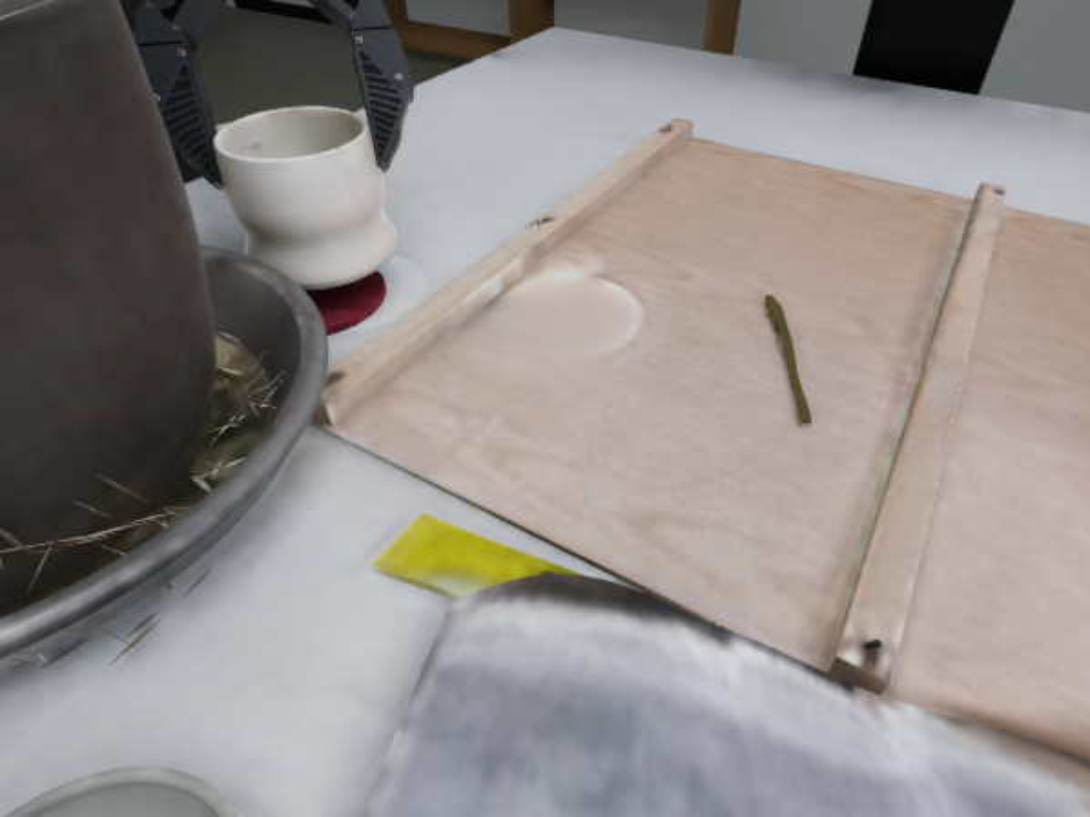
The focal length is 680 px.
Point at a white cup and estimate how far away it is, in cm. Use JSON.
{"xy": [318, 201], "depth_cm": 36.5}
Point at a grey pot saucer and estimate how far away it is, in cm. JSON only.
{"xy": [241, 287], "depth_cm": 38.3}
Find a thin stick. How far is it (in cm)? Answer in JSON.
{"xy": [802, 407], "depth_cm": 35.4}
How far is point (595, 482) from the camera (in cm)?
31.6
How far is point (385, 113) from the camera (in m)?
0.389
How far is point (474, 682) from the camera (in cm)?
21.9
